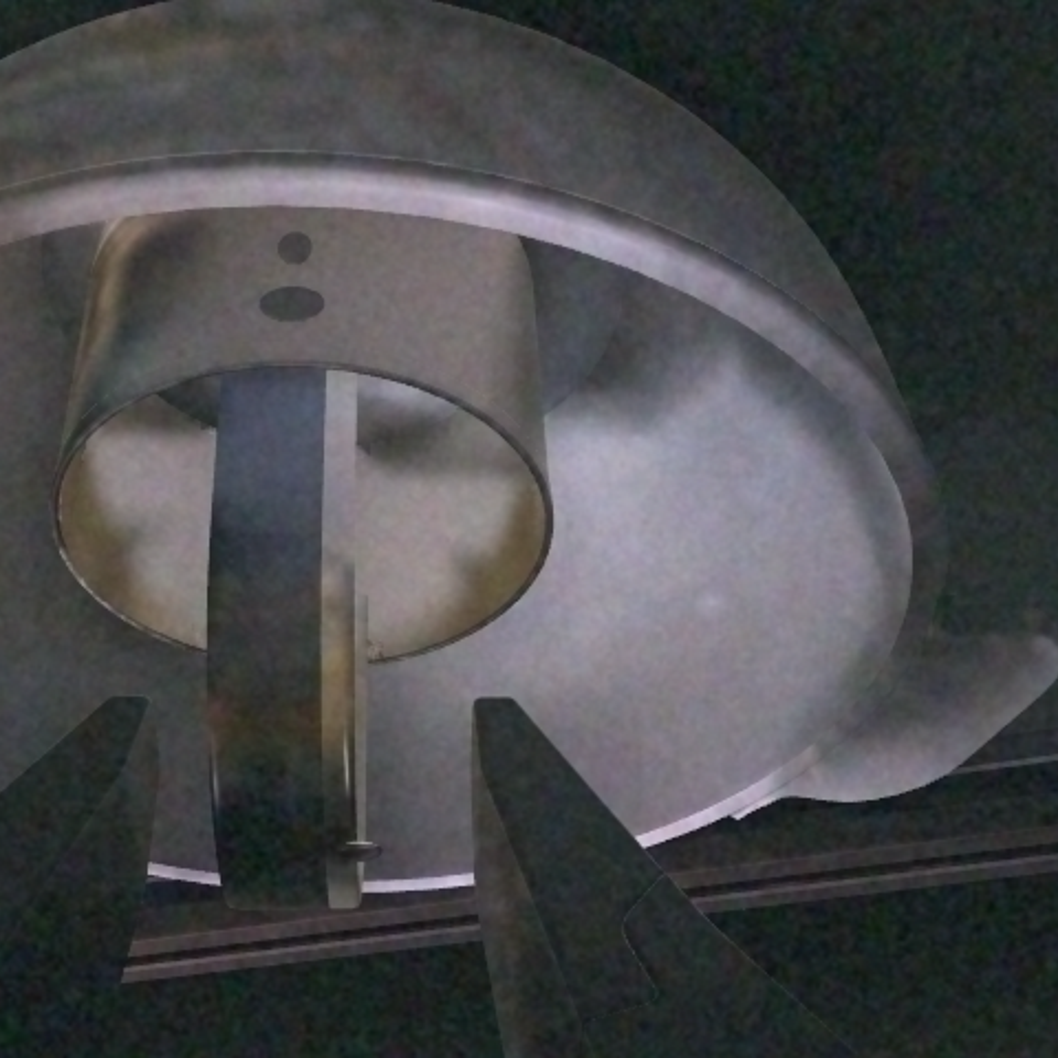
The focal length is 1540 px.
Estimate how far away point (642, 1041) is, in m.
0.097
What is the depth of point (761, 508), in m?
0.184
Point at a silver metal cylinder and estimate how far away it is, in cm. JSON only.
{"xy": [232, 565], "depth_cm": 13.5}
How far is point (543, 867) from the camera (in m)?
0.118
